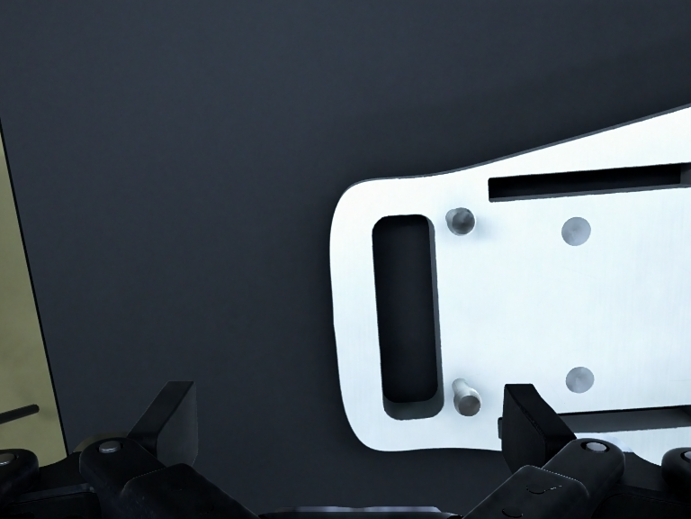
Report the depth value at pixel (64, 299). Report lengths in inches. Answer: The distance from the camera to pixel (64, 299) is 12.3 inches.
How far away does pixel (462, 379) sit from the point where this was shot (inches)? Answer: The distance between the lens and pixel (462, 379) is 11.4 inches.
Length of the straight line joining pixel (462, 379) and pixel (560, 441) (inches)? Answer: The straight-line distance between pixel (462, 379) and pixel (560, 441) is 6.1 inches.
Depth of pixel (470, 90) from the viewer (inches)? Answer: The image puts pixel (470, 90) at a depth of 11.5 inches.
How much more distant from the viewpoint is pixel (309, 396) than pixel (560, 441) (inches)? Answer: Depth-wise, pixel (309, 396) exceeds pixel (560, 441) by 7.1 inches.
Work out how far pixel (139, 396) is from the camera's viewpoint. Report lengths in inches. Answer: Looking through the camera, pixel (139, 396) is about 12.6 inches away.
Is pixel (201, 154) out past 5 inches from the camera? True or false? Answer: true
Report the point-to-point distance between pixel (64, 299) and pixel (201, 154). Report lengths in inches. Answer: The direct distance between pixel (64, 299) and pixel (201, 154) works out to 3.9 inches.
